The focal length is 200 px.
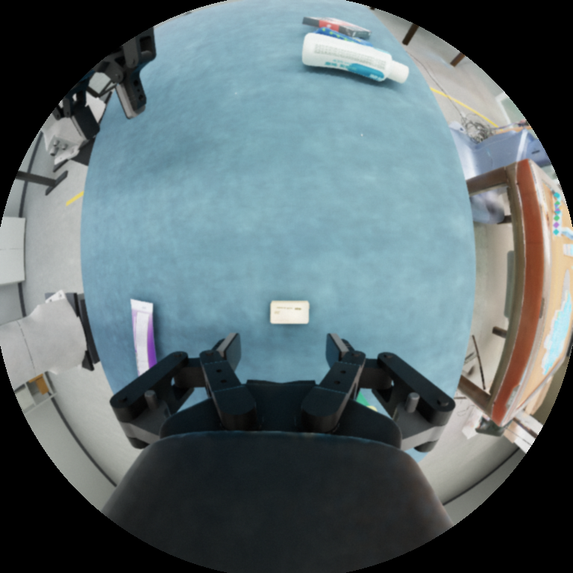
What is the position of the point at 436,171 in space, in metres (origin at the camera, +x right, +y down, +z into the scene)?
(0.226, -0.173, 0.210)

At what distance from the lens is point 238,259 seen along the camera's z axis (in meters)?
0.234

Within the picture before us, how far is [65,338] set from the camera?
206 mm

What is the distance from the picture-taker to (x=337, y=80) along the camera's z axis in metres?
0.193

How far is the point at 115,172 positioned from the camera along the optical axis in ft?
0.712

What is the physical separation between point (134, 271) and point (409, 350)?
420mm

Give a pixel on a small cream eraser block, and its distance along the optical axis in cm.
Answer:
[295,313], 22.6 cm

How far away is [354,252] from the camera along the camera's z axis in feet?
0.755

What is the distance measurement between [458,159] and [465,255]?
17.0 centimetres

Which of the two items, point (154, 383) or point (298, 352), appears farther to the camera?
point (298, 352)

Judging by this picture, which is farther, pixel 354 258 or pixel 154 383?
pixel 354 258

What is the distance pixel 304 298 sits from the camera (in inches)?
9.37

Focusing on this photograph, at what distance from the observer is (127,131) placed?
8.10 inches

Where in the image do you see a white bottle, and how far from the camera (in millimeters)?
[334, 63], 163 millimeters

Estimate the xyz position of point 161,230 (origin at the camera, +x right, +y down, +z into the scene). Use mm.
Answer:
(-170, -76, 230)

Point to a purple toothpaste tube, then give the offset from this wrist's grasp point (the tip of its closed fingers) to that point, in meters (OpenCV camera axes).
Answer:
(145, 326), offset (-0.190, 0.009, 0.075)

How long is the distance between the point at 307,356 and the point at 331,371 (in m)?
0.177

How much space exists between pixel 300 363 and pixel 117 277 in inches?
12.11

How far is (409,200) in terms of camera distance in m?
0.219
